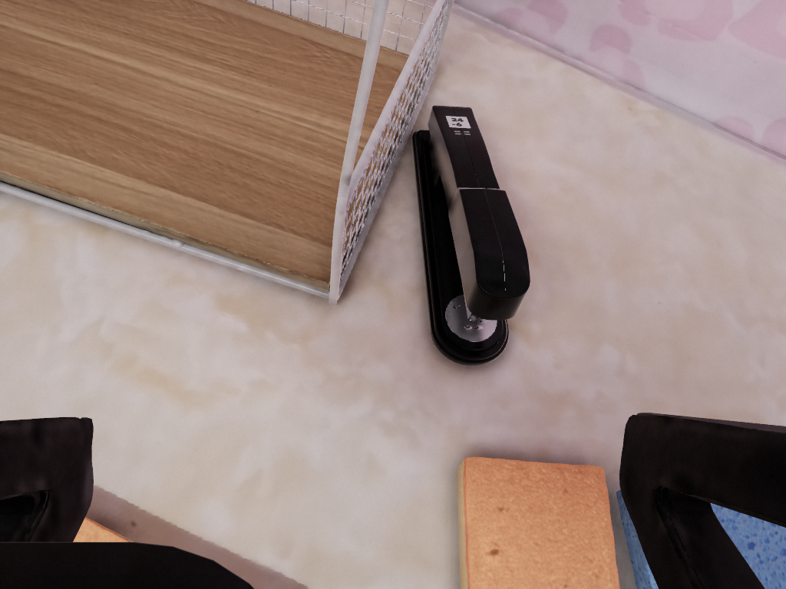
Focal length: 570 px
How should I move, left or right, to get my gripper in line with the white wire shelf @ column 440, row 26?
Right.
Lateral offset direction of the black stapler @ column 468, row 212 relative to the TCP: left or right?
Right.
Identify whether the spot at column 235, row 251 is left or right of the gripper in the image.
Left.
